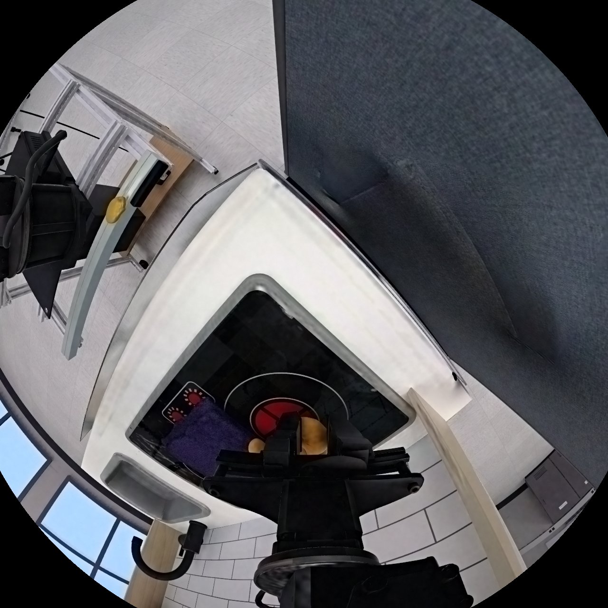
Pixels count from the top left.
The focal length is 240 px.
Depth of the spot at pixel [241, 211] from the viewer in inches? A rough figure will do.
It's about 6 in away.
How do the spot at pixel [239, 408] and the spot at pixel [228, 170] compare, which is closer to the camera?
Going with the spot at pixel [239, 408].
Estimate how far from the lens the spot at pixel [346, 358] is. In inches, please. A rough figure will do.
6 in from the camera.
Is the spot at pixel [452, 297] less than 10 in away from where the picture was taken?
nope
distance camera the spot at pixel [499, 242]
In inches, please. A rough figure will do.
Close to 7 in.
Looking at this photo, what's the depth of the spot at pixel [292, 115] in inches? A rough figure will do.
About 13 in from the camera.
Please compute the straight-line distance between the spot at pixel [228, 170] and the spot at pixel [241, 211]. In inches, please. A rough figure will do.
The distance is about 30 in.
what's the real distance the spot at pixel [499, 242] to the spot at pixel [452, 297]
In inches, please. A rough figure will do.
That's roughly 10 in.
